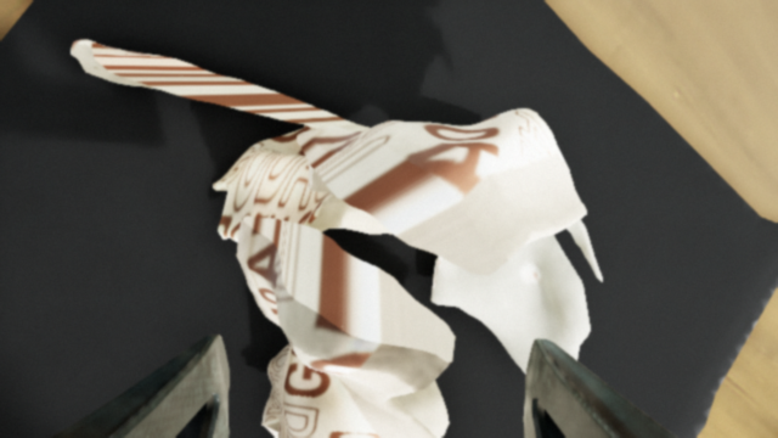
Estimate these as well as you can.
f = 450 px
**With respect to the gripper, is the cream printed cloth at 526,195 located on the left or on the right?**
right

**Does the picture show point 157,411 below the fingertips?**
yes

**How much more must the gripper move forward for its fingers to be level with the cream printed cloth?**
1.4 centimeters

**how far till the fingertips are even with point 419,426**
0.7 centimeters

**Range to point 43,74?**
12.9 centimeters

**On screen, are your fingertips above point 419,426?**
yes

